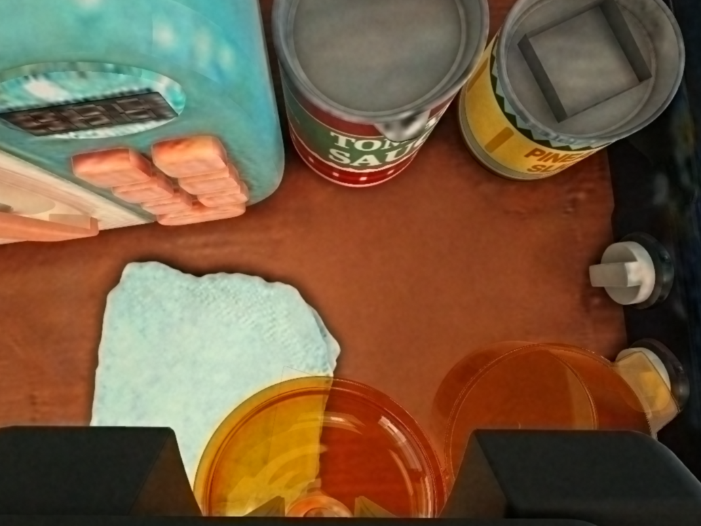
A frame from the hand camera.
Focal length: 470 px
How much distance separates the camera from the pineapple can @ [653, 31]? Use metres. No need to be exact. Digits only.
0.19

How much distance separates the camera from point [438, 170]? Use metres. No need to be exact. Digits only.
0.24

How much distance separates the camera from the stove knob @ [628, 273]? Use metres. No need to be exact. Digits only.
0.21

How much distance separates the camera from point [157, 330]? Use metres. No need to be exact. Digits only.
0.21

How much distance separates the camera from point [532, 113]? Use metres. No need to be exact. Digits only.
0.19

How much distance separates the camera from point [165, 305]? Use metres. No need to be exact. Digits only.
0.21

